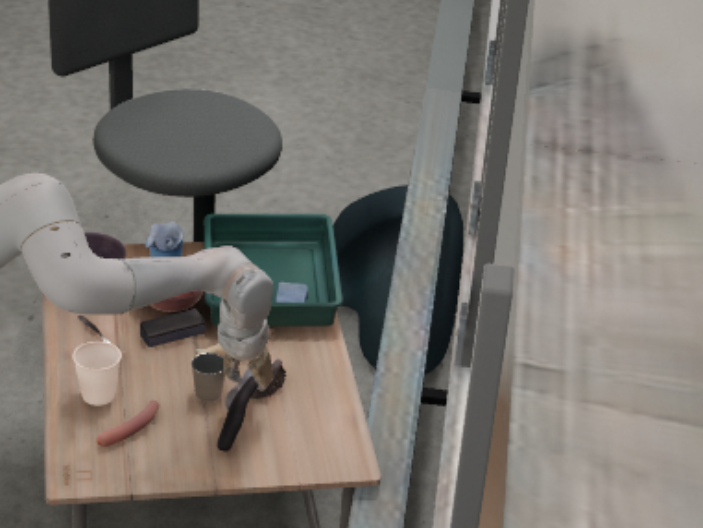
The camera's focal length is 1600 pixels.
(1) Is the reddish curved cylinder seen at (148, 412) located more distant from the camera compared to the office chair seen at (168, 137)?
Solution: No
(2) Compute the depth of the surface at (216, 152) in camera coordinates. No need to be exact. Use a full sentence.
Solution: The depth at the surface at (216, 152) is 3.6 m.
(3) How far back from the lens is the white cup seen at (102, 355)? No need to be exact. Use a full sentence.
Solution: The estimated depth of the white cup seen at (102, 355) from the camera is 3.0 m.
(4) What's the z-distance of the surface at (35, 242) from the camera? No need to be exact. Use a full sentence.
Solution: The range from the camera to the surface at (35, 242) is 2.5 m.
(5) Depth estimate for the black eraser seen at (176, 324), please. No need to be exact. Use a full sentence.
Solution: The black eraser seen at (176, 324) lies at roughly 3.2 m from the camera.
